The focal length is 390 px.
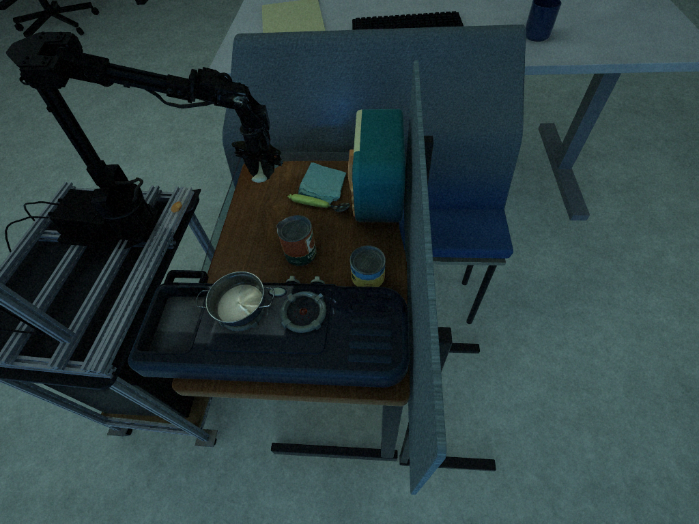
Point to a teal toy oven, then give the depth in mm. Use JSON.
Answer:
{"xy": [382, 176], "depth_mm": 731}

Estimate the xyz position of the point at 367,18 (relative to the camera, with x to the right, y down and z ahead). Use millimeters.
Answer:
(61, -822, 1317)

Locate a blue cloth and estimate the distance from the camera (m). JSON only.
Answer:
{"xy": [315, 181], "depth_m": 0.931}

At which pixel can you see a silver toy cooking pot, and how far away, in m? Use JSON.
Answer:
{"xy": [238, 295], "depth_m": 0.695}

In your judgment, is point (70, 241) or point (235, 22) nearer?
point (70, 241)

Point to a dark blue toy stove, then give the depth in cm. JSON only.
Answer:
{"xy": [334, 342], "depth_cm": 64.8}

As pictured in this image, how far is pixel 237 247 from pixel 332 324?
0.994 feet

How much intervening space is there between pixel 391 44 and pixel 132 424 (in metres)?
1.290

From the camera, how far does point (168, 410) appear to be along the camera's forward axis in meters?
0.962

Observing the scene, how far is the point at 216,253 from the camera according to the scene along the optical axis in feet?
2.721

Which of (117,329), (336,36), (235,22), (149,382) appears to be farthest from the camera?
(235,22)

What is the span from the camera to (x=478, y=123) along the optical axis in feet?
3.241

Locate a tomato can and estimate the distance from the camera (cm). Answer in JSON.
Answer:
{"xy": [296, 255], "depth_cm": 76.6}

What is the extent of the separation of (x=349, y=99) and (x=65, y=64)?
0.630 metres

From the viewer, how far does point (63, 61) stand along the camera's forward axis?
1.817 feet

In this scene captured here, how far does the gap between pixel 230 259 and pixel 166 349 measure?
21.7 centimetres

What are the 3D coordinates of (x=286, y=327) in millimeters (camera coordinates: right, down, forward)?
(-107, 112, 663)

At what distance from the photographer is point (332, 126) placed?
40.13 inches

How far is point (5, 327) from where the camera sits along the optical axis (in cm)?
79.5

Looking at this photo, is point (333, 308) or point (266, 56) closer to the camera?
point (333, 308)

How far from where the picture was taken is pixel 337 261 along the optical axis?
798 mm

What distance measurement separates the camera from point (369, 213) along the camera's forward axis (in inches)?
31.62
